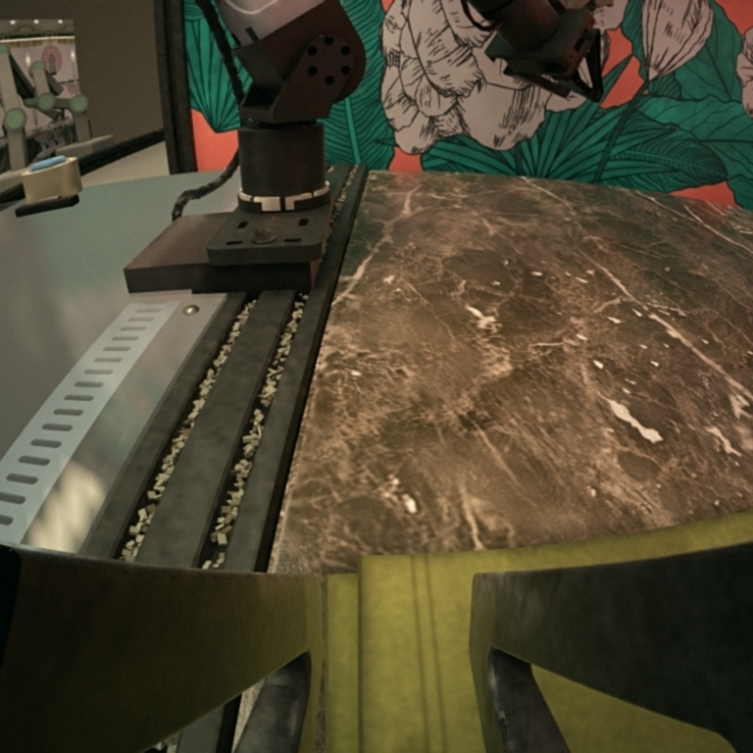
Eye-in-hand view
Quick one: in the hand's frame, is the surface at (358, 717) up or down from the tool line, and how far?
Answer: 1.6 inches down
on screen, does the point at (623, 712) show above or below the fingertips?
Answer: below
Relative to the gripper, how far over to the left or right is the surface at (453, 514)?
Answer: 0.8 inches right
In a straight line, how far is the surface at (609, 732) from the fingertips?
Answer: roughly 2.7 inches
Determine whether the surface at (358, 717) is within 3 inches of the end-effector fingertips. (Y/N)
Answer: Y
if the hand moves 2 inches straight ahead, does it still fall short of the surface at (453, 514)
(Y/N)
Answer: Y
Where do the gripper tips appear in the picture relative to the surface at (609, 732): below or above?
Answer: above
